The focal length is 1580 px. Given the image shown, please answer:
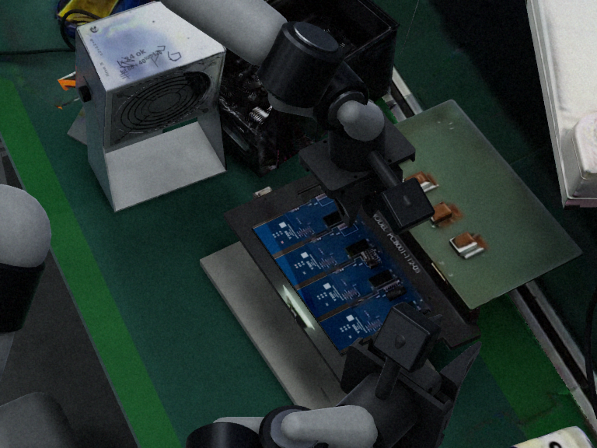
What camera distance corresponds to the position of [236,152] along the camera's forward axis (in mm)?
1885

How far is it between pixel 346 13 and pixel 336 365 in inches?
20.52

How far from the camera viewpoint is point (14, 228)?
4.255 ft

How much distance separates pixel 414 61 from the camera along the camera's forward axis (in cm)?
200.4

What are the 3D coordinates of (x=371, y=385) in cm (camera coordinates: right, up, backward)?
(6.1, -13.5, -131.5)

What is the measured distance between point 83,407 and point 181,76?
989 millimetres

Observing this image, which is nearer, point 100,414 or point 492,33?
point 492,33

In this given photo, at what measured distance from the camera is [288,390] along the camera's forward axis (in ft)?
5.54

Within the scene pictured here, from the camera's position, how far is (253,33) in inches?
56.11

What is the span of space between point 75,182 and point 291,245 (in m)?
0.33

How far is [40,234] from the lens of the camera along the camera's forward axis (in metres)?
1.31

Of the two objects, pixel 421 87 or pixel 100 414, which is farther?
pixel 100 414

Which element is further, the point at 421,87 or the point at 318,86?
the point at 421,87

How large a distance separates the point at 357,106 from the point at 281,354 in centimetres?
36.4

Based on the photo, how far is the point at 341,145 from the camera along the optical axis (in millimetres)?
1531

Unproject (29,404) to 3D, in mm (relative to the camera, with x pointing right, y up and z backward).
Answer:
(-397, -266, -2322)

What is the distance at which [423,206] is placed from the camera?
1.51m

